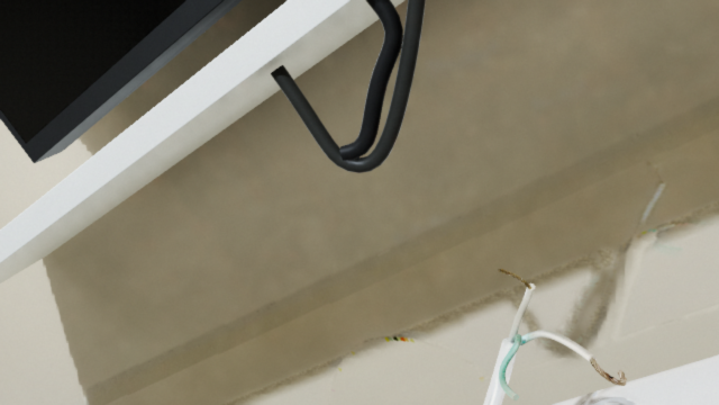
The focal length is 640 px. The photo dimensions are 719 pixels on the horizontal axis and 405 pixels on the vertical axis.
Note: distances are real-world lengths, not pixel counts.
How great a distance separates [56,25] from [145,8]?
0.093 metres

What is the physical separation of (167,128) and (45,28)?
235 mm

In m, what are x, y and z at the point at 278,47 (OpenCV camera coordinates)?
(-0.045, -0.085, 0.355)

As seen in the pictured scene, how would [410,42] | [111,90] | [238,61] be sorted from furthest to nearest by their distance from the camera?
1. [111,90]
2. [238,61]
3. [410,42]

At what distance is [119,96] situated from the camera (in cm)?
57.4

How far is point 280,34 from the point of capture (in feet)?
1.154

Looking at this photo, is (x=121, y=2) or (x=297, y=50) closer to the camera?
(x=297, y=50)

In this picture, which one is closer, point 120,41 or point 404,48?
point 404,48

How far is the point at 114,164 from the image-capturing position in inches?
16.78

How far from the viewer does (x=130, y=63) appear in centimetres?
53.6

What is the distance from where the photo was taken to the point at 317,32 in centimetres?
36.9

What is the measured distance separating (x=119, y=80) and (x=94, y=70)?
2.5 cm

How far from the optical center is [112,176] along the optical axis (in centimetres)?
43.0

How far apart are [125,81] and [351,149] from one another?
26.8 centimetres

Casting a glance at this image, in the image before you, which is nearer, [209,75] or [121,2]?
[209,75]

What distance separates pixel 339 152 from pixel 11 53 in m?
0.371

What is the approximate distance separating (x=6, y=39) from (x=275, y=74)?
33.8 centimetres

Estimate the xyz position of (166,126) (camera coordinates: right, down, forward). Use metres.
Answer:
(-0.120, -0.047, 0.400)

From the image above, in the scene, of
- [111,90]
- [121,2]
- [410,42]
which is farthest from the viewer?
[111,90]

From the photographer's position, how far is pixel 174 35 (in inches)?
20.15

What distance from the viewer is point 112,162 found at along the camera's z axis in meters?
0.426

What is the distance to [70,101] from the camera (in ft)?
1.877

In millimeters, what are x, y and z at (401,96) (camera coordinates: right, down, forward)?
(23, -58, 350)
